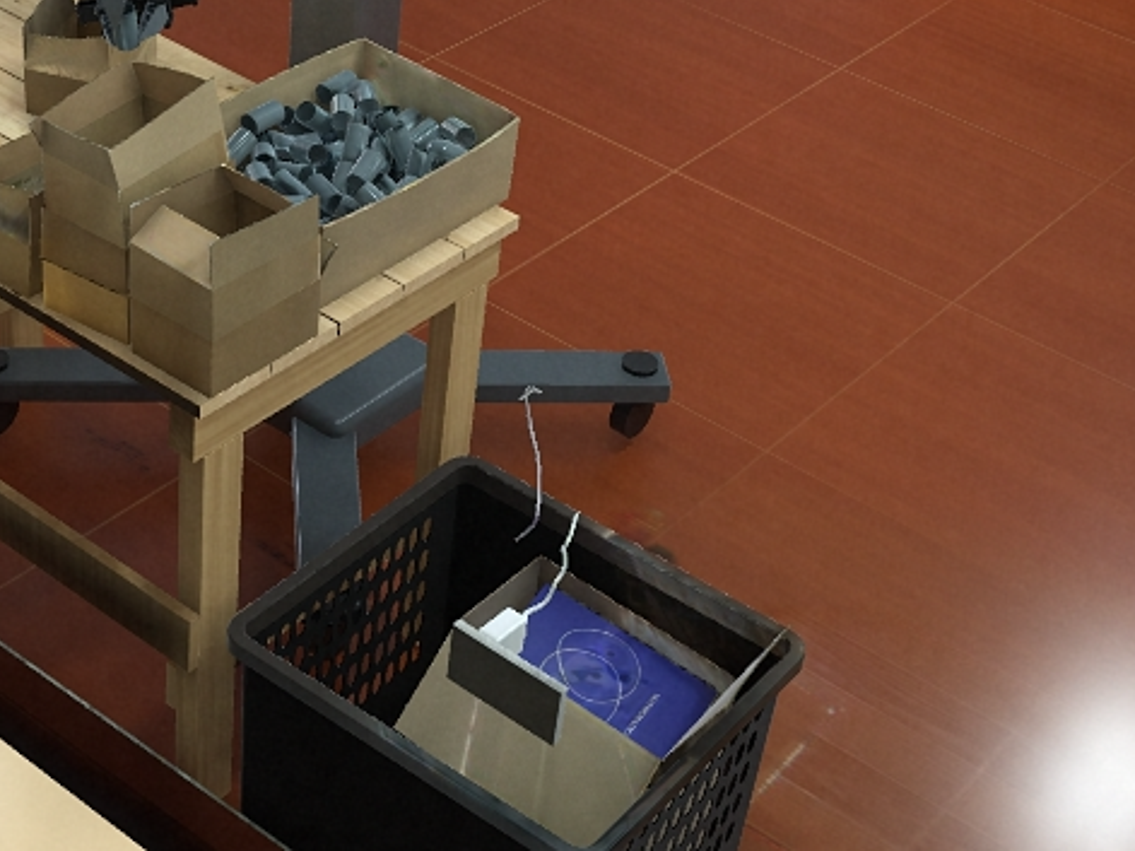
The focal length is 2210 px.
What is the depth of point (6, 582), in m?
3.051
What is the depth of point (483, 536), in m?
2.813
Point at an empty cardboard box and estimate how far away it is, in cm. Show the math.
Position in the image: (249, 244)
Edges: (130, 292), (317, 206)
Span in pixels = sqrt((317 - 130)^2 + (292 - 206)^2) = 206 px
Real span ≈ 21.7 cm
Distance from the camera = focal length * real span / span in pixels = 2210 * 21.7 / 206 = 232.8 cm
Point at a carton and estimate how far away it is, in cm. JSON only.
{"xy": [239, 353], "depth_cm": 233.8}
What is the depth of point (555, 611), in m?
2.697
